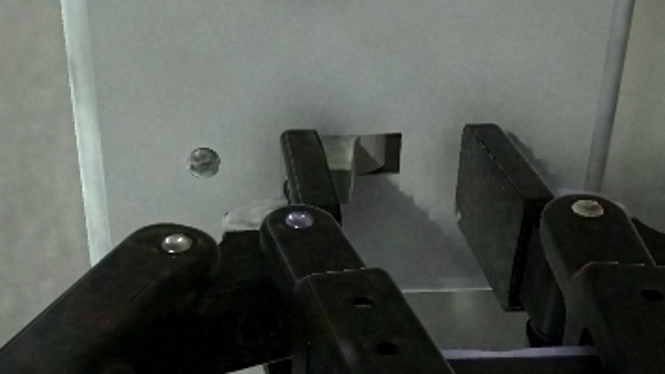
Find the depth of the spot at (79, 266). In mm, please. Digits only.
188
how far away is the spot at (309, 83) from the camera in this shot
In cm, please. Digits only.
17.2
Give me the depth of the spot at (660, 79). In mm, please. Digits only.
186
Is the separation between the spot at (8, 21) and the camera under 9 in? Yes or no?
yes
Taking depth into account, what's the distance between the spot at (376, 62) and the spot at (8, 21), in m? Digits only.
0.074
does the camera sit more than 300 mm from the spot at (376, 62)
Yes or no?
no
